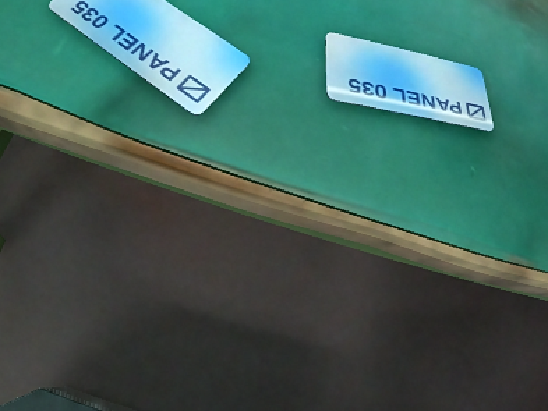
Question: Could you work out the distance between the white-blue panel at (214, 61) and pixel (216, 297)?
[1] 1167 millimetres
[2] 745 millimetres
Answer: [2]

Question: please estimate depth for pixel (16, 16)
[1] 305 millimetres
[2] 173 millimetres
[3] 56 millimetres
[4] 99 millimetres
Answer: [2]

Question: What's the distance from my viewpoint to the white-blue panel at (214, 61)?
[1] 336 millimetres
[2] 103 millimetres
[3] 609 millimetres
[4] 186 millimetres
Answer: [4]

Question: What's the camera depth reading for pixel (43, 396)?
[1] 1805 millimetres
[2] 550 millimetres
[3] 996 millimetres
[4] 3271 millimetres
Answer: [2]

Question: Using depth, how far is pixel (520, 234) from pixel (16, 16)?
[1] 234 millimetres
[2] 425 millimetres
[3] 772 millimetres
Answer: [1]

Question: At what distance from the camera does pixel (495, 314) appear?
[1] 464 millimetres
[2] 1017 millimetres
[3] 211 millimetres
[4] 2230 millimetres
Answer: [2]

